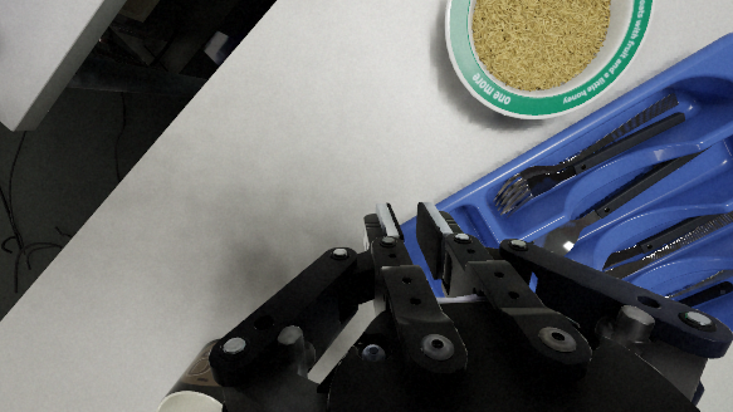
1. What distance separates the grains at (490,40) from the camera? No need to be exact.
approx. 30 centimetres
2. From the camera, how far is the white bowl at (640,8)? No need to be exact.
approx. 28 centimetres
3. Q: distance between the white bowl at (640,8) and the knife at (665,250)? No need to be exact.
approx. 25 centimetres
4. Is point (358,408) further away from the camera than the ribbed fork at (644,114)? (Y/N)
N
5. Find the depth of the knife at (665,250). No need to be exact.
approx. 37 centimetres
6. So how far away from us is the black-handled utensil at (718,292) in this picture? No need to be exact.
approx. 38 centimetres
